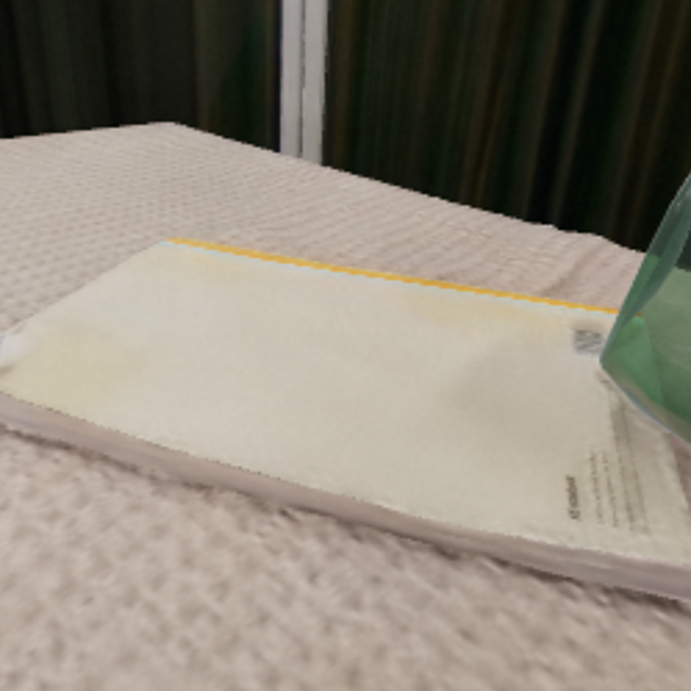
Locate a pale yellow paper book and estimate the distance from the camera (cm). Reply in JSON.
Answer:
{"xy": [242, 381], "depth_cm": 20.2}

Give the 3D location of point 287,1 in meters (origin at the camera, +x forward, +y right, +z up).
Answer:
(0.629, -0.057, 0.345)

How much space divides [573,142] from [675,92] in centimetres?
8.4

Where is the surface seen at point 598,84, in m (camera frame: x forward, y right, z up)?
(0.512, 0.204, 0.212)

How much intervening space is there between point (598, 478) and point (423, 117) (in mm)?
511

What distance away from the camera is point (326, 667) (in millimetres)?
129

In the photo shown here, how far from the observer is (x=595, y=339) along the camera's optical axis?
0.242 metres

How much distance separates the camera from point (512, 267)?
32.3cm

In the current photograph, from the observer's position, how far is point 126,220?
34.8 cm

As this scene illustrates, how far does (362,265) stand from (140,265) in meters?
0.103

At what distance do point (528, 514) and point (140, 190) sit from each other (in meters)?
0.328

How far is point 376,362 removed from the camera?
219 millimetres

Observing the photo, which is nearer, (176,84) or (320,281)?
(320,281)

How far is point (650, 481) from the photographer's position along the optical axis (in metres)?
0.171

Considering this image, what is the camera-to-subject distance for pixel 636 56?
0.488 metres

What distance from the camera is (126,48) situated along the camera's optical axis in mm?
648

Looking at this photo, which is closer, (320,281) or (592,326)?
(592,326)
